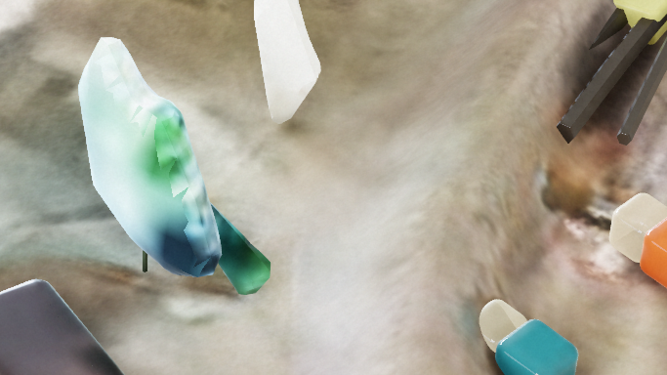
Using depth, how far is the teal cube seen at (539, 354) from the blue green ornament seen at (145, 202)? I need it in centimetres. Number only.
9.9

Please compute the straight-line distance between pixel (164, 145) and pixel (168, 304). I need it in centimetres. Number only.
4.7

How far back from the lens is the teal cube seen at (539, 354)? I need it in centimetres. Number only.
65.7

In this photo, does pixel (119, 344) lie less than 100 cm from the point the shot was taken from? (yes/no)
Yes.

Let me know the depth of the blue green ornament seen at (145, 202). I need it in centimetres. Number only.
66.0

